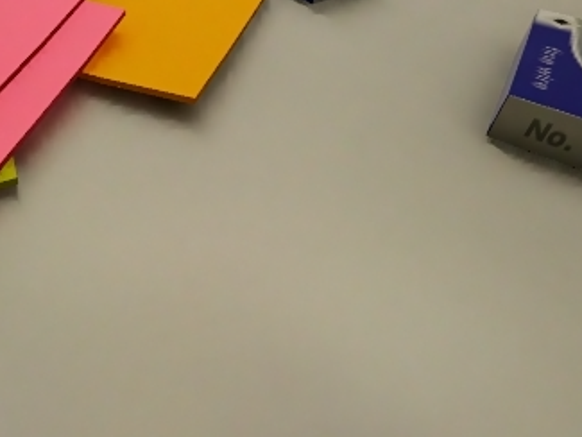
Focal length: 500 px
Q: 30 centimeters: is the small blue box at (561, 110) farther than that from the camera? (yes/no)
A: No.
Q: What is the distance between the camera and point (47, 434)? Use centimeters.
A: 7.4 centimeters.
Q: distance camera point (378, 330)
Use centimeters.
A: 9.8 centimeters.
Q: Kindly provide the distance between point (102, 67) and the small blue box at (561, 110). Use centimeters.
A: 10.6 centimeters.
Q: Find the distance between point (258, 43) and the camera. Use centimeters.
A: 15.1 centimeters.
Q: Which object, point (102, 67) or point (260, 389), has more distance to the camera?
A: Point (102, 67).
Q: What's the distance from my viewpoint to point (153, 299)? Use centimeters.
A: 9.1 centimeters.
Q: How far does the camera sit from point (269, 226)? Use centimeters.
A: 10.7 centimeters.
